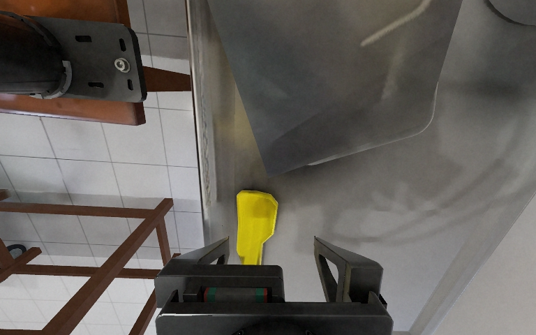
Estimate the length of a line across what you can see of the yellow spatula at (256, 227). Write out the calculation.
Actual span ≈ 4.4 cm
Edges: (238, 227), (274, 227)
Span in pixels = 274 − 238 = 36 px
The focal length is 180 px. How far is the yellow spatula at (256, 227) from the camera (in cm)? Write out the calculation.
Distance = focal length × actual span ÷ span in pixels = 180 × 4.4 ÷ 36 = 22.0 cm
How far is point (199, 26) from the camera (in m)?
0.15
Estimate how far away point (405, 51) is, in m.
0.11
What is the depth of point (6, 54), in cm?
14.1
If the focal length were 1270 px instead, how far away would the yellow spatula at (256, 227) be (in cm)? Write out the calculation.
Distance = focal length × actual span ÷ span in pixels = 1270 × 4.4 ÷ 36 = 155.2 cm
